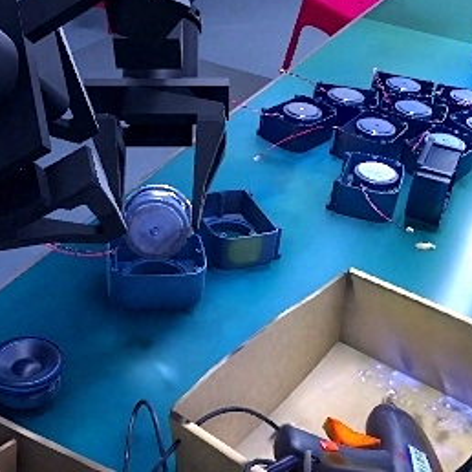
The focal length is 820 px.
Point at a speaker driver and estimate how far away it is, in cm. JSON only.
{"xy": [160, 236], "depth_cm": 56.3}
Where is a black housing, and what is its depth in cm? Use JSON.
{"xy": [434, 183], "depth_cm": 79.0}
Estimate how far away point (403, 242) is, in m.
0.796
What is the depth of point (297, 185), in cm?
87.2
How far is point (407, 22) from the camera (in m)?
1.402
